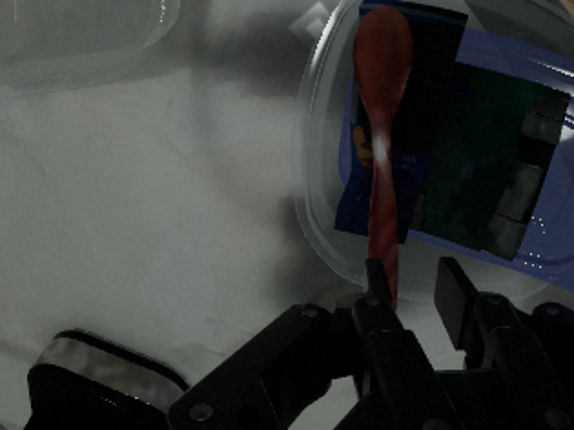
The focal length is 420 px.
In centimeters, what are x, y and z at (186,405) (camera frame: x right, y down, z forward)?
(-2.2, 3.9, 7.9)

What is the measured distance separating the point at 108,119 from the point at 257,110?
3.71 inches

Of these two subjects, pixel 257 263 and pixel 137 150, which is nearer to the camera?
pixel 137 150

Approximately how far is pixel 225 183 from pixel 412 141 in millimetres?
115

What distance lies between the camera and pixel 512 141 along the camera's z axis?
174mm

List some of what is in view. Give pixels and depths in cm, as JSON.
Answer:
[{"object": "red spoon", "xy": [387, 64], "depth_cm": 18.1}, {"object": "green packet", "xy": [472, 175], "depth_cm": 18.6}]

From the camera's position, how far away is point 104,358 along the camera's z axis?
296mm

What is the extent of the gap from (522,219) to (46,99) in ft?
0.956

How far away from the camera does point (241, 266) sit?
0.275 meters

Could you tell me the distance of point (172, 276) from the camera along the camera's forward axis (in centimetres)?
28.3

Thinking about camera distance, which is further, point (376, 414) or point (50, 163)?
point (50, 163)

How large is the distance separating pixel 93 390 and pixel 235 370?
247 mm

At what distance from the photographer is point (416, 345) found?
89 millimetres

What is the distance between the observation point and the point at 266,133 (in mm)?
238

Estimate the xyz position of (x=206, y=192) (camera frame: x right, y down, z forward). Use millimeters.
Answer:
(-49, -15, 256)

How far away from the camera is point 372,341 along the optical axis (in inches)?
3.67

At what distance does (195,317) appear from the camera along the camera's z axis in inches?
11.65

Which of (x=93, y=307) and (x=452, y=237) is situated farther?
(x=93, y=307)
